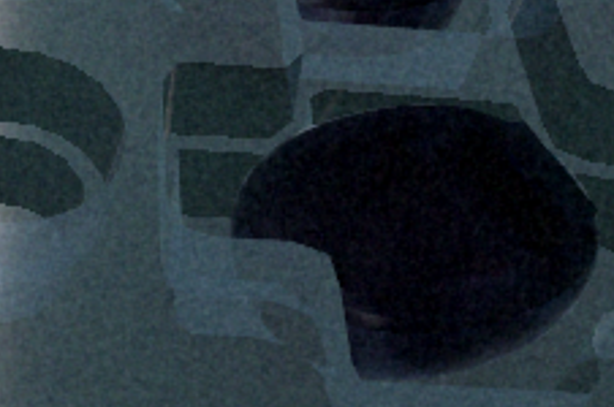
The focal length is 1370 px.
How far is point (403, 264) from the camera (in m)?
0.112
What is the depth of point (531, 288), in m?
0.109
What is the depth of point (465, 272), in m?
0.112
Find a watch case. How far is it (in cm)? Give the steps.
Position in the image: (463, 245)
Edge pixels: (325, 122), (530, 344)
Apparent size = sqrt((530 - 325)^2 + (344 - 122)^2) = 302 px
Actual size: about 2.5 cm
Distance = focal length * actual size / apparent size = 1370 * 2.5 / 302 = 11.3 cm
